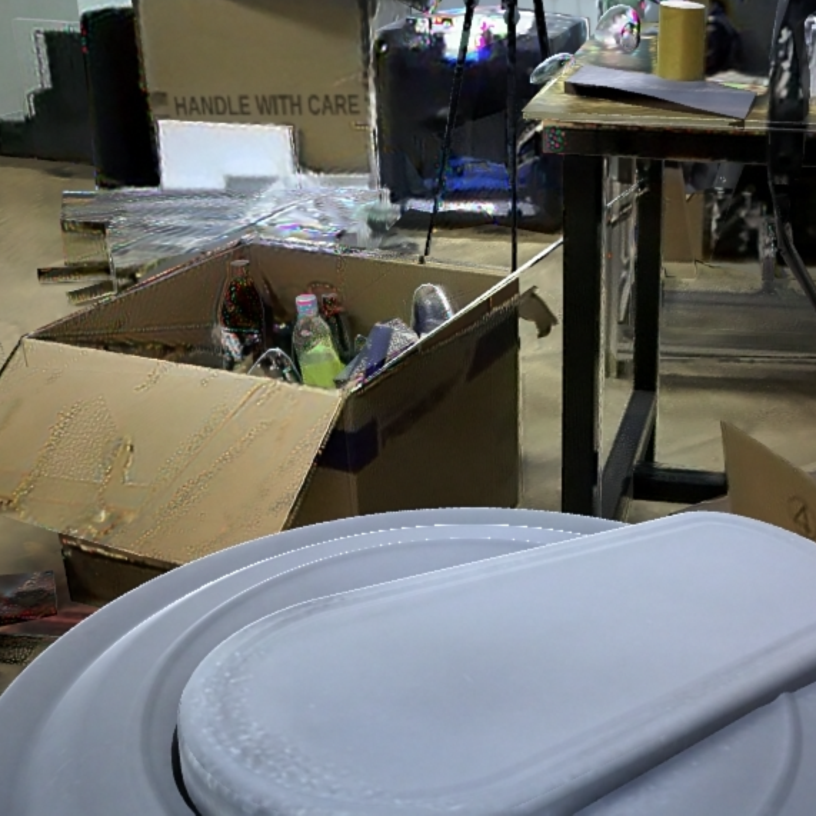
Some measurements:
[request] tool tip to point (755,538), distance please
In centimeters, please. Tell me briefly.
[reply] Point (755,538) lies roughly 3.5 cm from the fingertips.
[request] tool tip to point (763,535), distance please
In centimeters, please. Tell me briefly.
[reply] Point (763,535) lies roughly 3.6 cm from the fingertips.
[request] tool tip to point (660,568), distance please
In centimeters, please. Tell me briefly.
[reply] Point (660,568) lies roughly 2.6 cm from the fingertips.
